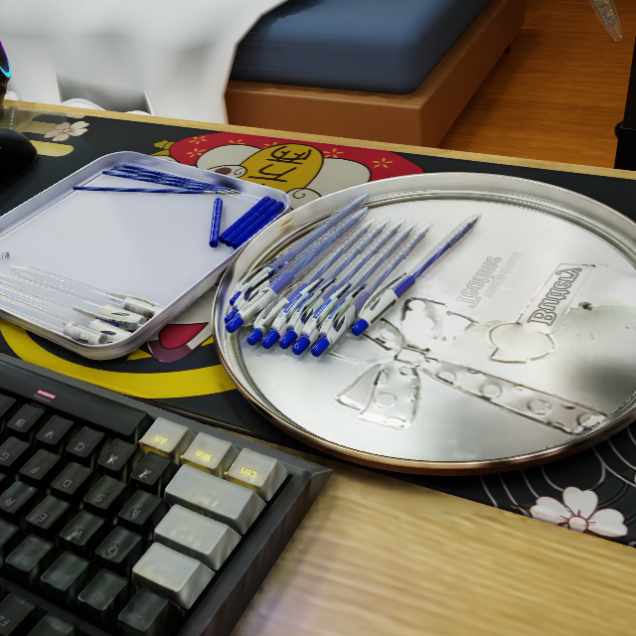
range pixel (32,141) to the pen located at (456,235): 40.4 cm.
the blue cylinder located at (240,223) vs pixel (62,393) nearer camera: Pixel (62,393).
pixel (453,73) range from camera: 203.3 cm.
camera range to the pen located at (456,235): 48.5 cm.
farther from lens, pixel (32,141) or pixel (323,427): Pixel (32,141).
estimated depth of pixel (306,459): 37.6 cm.
